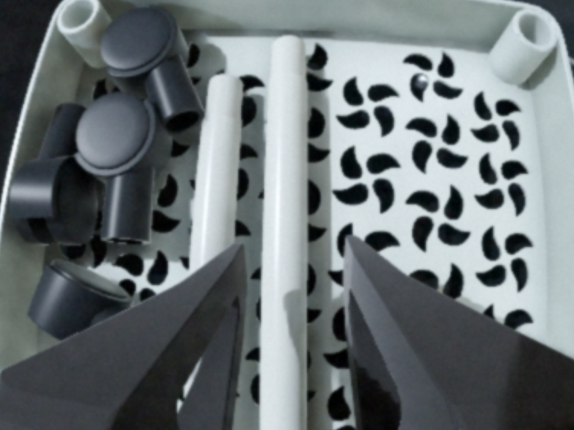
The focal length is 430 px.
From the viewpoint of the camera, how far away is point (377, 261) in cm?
8.5

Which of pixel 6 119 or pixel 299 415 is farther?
pixel 6 119

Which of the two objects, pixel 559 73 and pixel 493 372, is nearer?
pixel 493 372

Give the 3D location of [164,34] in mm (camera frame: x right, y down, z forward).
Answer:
(-46, -65, 145)

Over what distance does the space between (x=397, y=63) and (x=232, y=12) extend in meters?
0.07

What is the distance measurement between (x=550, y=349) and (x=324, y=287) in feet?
0.34

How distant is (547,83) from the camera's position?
5.61 inches

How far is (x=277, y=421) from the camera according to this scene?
0.12 metres

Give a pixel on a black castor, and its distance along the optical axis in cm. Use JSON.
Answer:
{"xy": [49, 212], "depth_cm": 12.5}

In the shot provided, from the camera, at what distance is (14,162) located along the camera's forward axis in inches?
5.22

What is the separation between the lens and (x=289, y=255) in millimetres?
135

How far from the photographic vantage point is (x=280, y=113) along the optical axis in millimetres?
144

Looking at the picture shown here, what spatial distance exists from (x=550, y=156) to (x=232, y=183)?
118mm

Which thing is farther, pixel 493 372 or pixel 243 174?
pixel 243 174

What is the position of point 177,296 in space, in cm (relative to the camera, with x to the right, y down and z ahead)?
(-1.9, 1.4, 7.3)

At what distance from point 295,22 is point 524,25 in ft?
0.30

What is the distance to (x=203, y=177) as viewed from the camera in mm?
142

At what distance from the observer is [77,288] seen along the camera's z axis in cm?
12.0
